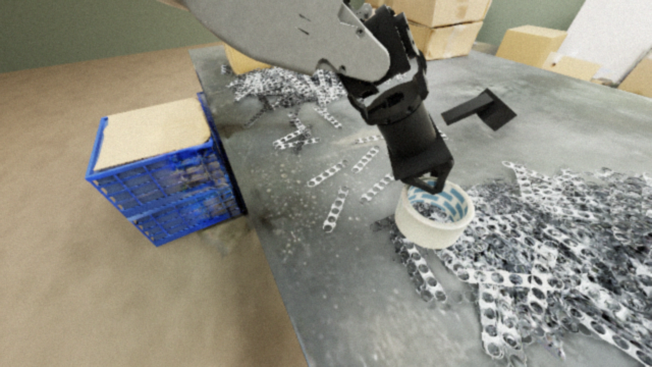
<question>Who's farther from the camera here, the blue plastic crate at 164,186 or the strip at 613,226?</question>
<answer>Farther: the blue plastic crate</answer>
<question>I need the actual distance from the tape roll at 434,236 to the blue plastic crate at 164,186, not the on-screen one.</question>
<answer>Roughly 135.2 cm.</answer>
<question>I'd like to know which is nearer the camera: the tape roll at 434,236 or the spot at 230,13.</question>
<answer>The spot at 230,13 is closest.</answer>
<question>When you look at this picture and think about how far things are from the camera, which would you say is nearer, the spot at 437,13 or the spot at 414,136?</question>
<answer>It's the spot at 414,136.</answer>
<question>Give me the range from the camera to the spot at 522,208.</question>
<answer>39.0 cm, roughly.</answer>
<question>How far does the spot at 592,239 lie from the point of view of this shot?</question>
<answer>33.3 cm or so.</answer>
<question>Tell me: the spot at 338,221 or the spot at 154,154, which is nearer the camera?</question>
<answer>The spot at 338,221 is closest.</answer>
